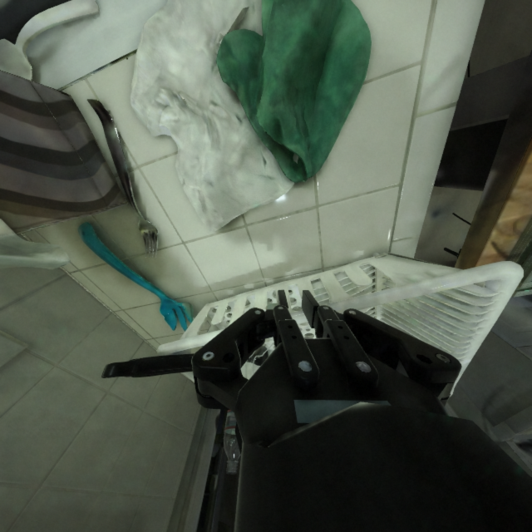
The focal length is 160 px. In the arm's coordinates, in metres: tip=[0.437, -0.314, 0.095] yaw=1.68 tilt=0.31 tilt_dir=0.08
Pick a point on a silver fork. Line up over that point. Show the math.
Silver fork: pixel (122, 173)
Spot straight below the gripper: (283, 250)
Error right in the image ≈ -0.214 m
Error up in the image ≈ 0.111 m
Image right, in the arm's axes = (cos(yaw), sin(yaw)) = (cos(1.68), sin(1.68)) = (-0.109, 0.994)
Image up, in the arm's axes = (-sin(yaw), cos(yaw)) = (-0.994, -0.109)
Move = error right × image right + error up × image up = -0.214 × (-0.109, 0.994) + 0.111 × (-0.994, -0.109) = (-0.087, -0.225) m
New position = tip + move = (0.437, -0.314) + (-0.087, -0.225) = (0.350, -0.539) m
Length of the move = √((-0.087)² + (-0.225)²) = 0.241 m
Lined up before the move (within 0.02 m)? 0.241 ≥ 0.02, so no
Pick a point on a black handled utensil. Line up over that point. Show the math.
Black handled utensil: pixel (165, 365)
Spot straight below the gripper: (283, 250)
Error right in the image ≈ -0.172 m
Error up in the image ≈ -0.119 m
Image right, in the arm's axes = (cos(yaw), sin(yaw)) = (cos(1.68), sin(1.68)) = (-0.109, 0.994)
Image up, in the arm's axes = (-sin(yaw), cos(yaw)) = (-0.994, -0.109)
Move = error right × image right + error up × image up = -0.172 × (-0.109, 0.994) + (-0.119) × (-0.994, -0.109) = (0.137, -0.158) m
New position = tip + move = (0.437, -0.314) + (0.137, -0.158) = (0.574, -0.472) m
Length of the move = √(0.137² + (-0.158)²) = 0.209 m
Lined up before the move (within 0.02 m)? 0.209 ≥ 0.02, so no
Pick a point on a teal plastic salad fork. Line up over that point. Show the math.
Teal plastic salad fork: pixel (103, 251)
Spot straight below the gripper: (283, 250)
Error right in the image ≈ -0.291 m
Error up in the image ≈ 0.004 m
Image right, in the arm's axes = (cos(yaw), sin(yaw)) = (cos(1.68), sin(1.68)) = (-0.109, 0.994)
Image up, in the arm's axes = (-sin(yaw), cos(yaw)) = (-0.994, -0.109)
Move = error right × image right + error up × image up = -0.291 × (-0.109, 0.994) + 0.004 × (-0.994, -0.109) = (0.028, -0.290) m
New position = tip + move = (0.437, -0.314) + (0.028, -0.290) = (0.465, -0.604) m
Length of the move = √(0.028² + (-0.290)²) = 0.291 m
Lined up before the move (within 0.02 m)? 0.291 ≥ 0.02, so no
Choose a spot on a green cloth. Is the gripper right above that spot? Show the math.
Green cloth: pixel (324, 82)
Spot straight below the gripper: (283, 250)
Error right in the image ≈ 0.027 m
Error up in the image ≈ 0.193 m
Image right, in the arm's axes = (cos(yaw), sin(yaw)) = (cos(1.68), sin(1.68)) = (-0.109, 0.994)
Image up, in the arm's axes = (-sin(yaw), cos(yaw)) = (-0.994, -0.109)
Move = error right × image right + error up × image up = 0.027 × (-0.109, 0.994) + 0.193 × (-0.994, -0.109) = (-0.195, 0.006) m
New position = tip + move = (0.437, -0.314) + (-0.195, 0.006) = (0.242, -0.308) m
Length of the move = √((-0.195)² + 0.006²) = 0.195 m
Lined up (within 0.02 m)? 0.195 ≥ 0.02, so no
